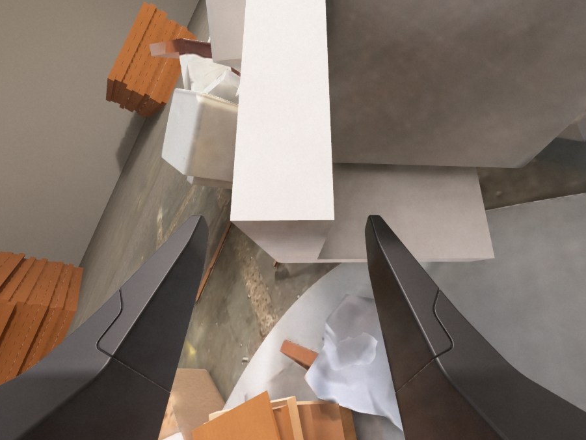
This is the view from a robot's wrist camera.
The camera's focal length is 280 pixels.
the spot at (508, 102) lateral offset from jaws (inches): right by 4.6
lateral correction for the spot at (321, 97) (inches): right by 0.5
axial distance tip to the short orange-brown strip near (297, 351) (inches): 1.7
fingers to the spot at (508, 102) forward along the gripper's pointing direction (inches): 3.0
the spot at (321, 97) depth along approach from the jaw tips (inches): 0.7
